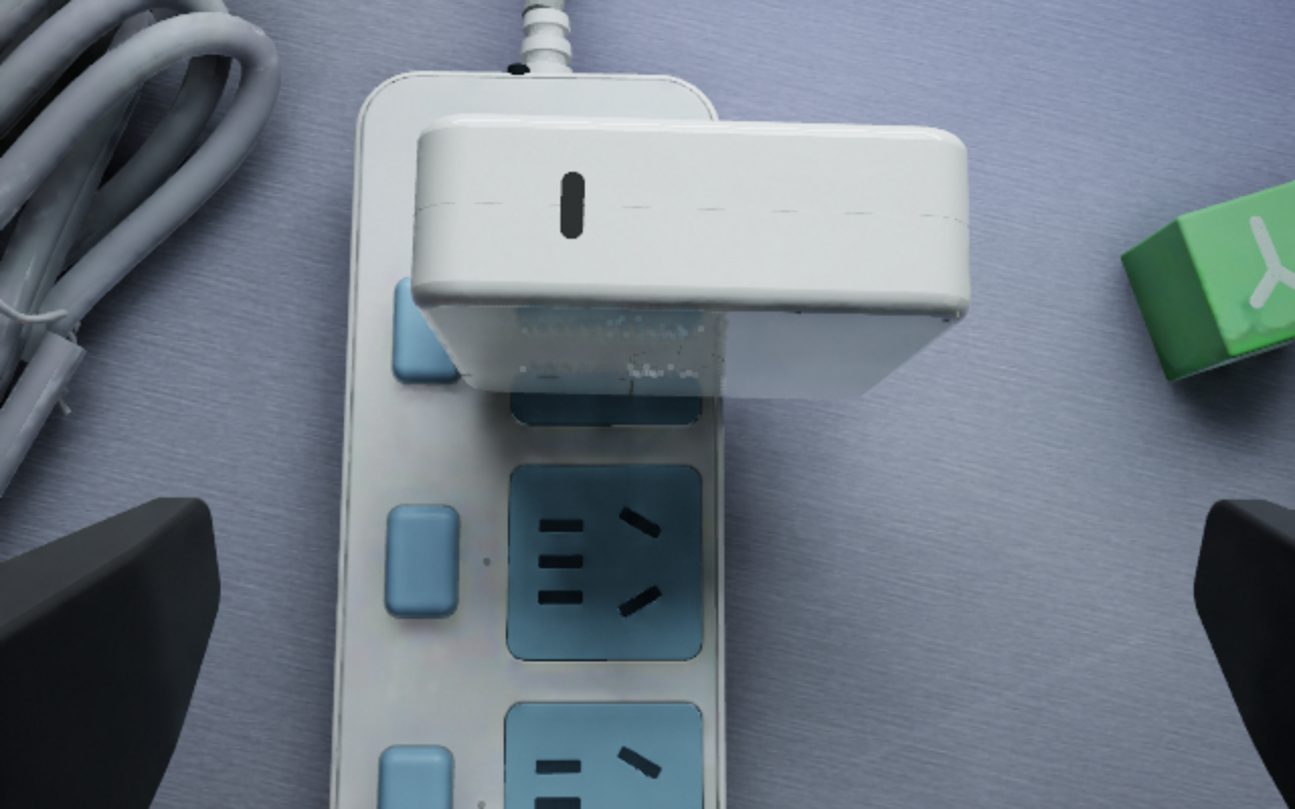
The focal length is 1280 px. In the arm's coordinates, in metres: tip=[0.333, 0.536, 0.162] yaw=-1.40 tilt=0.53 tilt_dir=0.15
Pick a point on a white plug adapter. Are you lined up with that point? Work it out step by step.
White plug adapter: at (850, 263)
Spot straight below the gripper: (657, 577)
Offset right in the picture ≈ 0.021 m
Offset up in the picture ≈ 0.038 m
Picture right, in the arm's axes = (cos(yaw), sin(yaw)) = (cos(-1.40), sin(-1.40)) = (0.170, -0.985)
Picture up, in the arm's axes = (-sin(yaw), cos(yaw)) = (0.985, 0.170)
Move = offset right * picture right + offset up * picture up = 0.021 * (0.170, -0.985) + 0.038 * (0.985, 0.170) = (0.041, -0.014) m
Target = tip + move = (0.333, 0.536) + (0.041, -0.014) = (0.374, 0.522) m
Length of the move = sqrt(0.041^2 + (-0.014)^2) = 0.043 m
Lined up (within 0.02 m)? 0.043 >= 0.02, so no
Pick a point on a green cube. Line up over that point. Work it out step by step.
Green cube: at (1215, 290)
Spot straight below the gripper: (657, 577)
Offset right in the picture ≈ 0.106 m
Offset up in the picture ≈ 0.055 m
Picture right, in the arm's axes = (cos(yaw), sin(yaw)) = (cos(-1.40), sin(-1.40)) = (0.170, -0.985)
Picture up, in the arm's axes = (-sin(yaw), cos(yaw)) = (0.985, 0.170)
Move = offset right * picture right + offset up * picture up = 0.106 * (0.170, -0.985) + 0.055 * (0.985, 0.170) = (0.072, -0.095) m
Target = tip + move = (0.333, 0.536) + (0.072, -0.095) = (0.405, 0.441) m
Length of the move = sqrt(0.072^2 + (-0.095)^2) = 0.119 m
Already lined up (within 0.02 m)? 0.119 >= 0.02, so no
